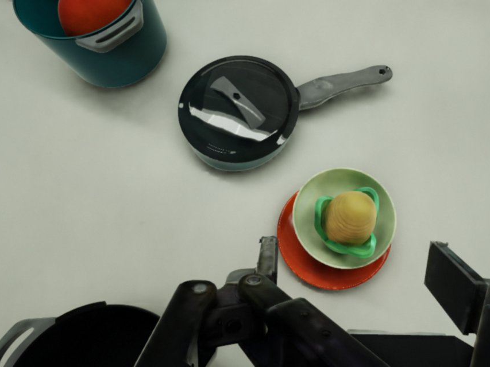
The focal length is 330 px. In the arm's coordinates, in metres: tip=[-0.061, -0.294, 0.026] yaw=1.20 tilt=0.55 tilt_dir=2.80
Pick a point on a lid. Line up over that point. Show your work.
Lid: at (253, 89)
Where the gripper would land: (327, 261)
Gap right in the picture ≈ -0.068 m
Gap up in the picture ≈ 0.154 m
Picture right, in the arm's axes = (cos(yaw), sin(yaw)) = (cos(1.20), sin(1.20)) = (0.362, 0.932)
Picture up, in the arm's axes = (-sin(yaw), cos(yaw)) = (-0.932, 0.362)
Move = gap right · picture right + gap up · picture up = -0.068 · (0.362, 0.932) + 0.154 · (-0.932, 0.362) = (-0.168, -0.008) m
New position = tip + move = (-0.061, -0.294) + (-0.168, -0.008) = (-0.229, -0.302) m
Distance to move = √((-0.168)² + (-0.008)²) = 0.168 m
Already lined up (within 0.02 m)? 0.168 ≥ 0.02, so no
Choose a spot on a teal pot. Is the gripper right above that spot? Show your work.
Teal pot: at (106, 58)
Where the gripper would land: (327, 261)
Gap right in the picture ≈ -0.203 m
Gap up in the picture ≈ 0.174 m
Picture right, in the arm's axes = (cos(yaw), sin(yaw)) = (cos(1.20), sin(1.20)) = (0.362, 0.932)
Picture up, in the arm's axes = (-sin(yaw), cos(yaw)) = (-0.932, 0.362)
Move = gap right · picture right + gap up · picture up = -0.203 · (0.362, 0.932) + 0.174 · (-0.932, 0.362) = (-0.236, -0.126) m
New position = tip + move = (-0.061, -0.294) + (-0.236, -0.126) = (-0.297, -0.420) m
Distance to move = √((-0.236)² + (-0.126)²) = 0.268 m
Lined up (within 0.02 m)? 0.268 ≥ 0.02, so no
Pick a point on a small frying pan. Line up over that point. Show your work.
Small frying pan: at (306, 92)
Where the gripper would land: (327, 261)
Gap right in the picture ≈ -0.017 m
Gap up in the picture ≈ 0.162 m
Picture right, in the arm's axes = (cos(yaw), sin(yaw)) = (cos(1.20), sin(1.20)) = (0.362, 0.932)
Picture up, in the arm's axes = (-sin(yaw), cos(yaw)) = (-0.932, 0.362)
Move = gap right · picture right + gap up · picture up = -0.017 · (0.362, 0.932) + 0.162 · (-0.932, 0.362) = (-0.157, 0.043) m
New position = tip + move = (-0.061, -0.294) + (-0.157, 0.043) = (-0.218, -0.251) m
Distance to move = √((-0.157)² + 0.043²) = 0.163 m
Already lined up (within 0.02 m)? 0.163 ≥ 0.02, so no
